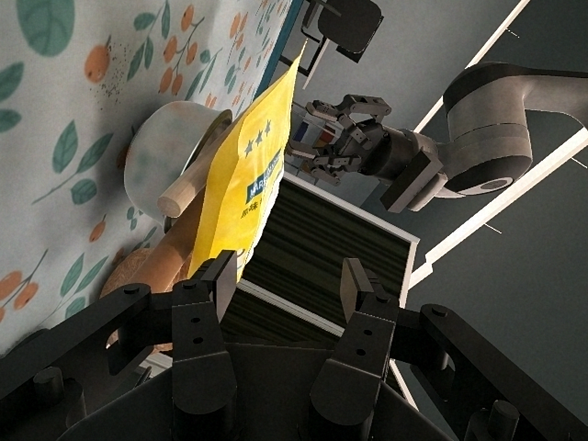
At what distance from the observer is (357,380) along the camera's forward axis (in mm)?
64

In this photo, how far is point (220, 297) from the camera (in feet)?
0.419

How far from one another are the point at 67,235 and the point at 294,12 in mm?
733

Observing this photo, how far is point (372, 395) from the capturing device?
0.198 ft

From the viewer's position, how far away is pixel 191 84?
33.5cm

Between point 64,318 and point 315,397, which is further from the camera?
point 64,318

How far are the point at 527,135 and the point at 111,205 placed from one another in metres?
0.509

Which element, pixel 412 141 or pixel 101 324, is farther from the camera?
pixel 412 141

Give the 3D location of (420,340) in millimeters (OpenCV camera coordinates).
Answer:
(43, 41, 105)

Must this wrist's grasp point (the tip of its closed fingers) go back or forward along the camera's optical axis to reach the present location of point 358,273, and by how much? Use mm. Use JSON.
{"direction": "back", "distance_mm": 20}

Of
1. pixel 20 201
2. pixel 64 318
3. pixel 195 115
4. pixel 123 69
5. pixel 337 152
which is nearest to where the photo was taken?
pixel 20 201

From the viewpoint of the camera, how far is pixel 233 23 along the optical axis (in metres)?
0.370

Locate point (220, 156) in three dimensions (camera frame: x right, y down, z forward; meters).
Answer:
(-0.052, -0.045, 0.217)

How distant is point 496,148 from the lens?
400mm

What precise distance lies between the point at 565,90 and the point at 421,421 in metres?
0.551

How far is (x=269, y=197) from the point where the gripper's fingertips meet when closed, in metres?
0.151

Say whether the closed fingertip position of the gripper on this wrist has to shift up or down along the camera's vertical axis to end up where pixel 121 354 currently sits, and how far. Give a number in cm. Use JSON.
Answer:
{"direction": "down", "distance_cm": 1.8}

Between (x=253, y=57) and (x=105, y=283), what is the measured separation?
43.9 cm

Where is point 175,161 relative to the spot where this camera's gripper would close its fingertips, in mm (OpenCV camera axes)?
(-90, -73, 85)

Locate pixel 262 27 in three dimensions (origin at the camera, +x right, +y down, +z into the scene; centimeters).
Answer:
(-5.2, -32.0, 50.9)

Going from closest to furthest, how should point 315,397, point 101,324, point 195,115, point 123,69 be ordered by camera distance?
point 315,397
point 101,324
point 123,69
point 195,115

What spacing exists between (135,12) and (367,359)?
23.2 cm

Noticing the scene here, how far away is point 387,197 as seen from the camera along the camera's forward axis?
44.0cm

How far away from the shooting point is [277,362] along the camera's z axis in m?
0.079

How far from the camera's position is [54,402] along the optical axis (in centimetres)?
7.0

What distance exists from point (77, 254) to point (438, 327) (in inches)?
11.71

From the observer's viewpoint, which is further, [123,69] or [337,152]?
[337,152]
